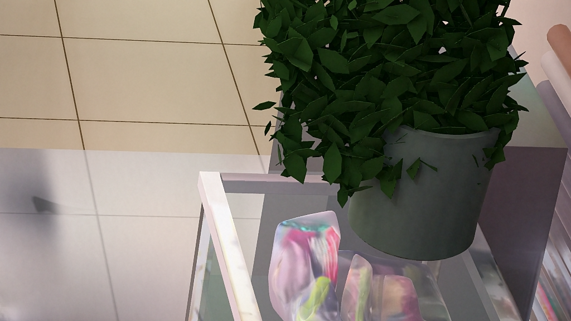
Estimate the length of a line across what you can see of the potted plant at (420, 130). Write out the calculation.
Real size ≈ 36.9 cm
Edges: (277, 130), (513, 130)
Size in the image = 513 - 277 = 236 px
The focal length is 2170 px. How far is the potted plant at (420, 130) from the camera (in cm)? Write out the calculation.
Distance from the camera = focal length × real size / size in the image = 2170 × 36.9 / 236 = 339.3 cm
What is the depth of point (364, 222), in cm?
348.9
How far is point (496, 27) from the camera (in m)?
3.38
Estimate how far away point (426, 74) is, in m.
3.32
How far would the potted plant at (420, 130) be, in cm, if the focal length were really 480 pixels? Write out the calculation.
Distance from the camera = focal length × real size / size in the image = 480 × 36.9 / 236 = 75.1 cm
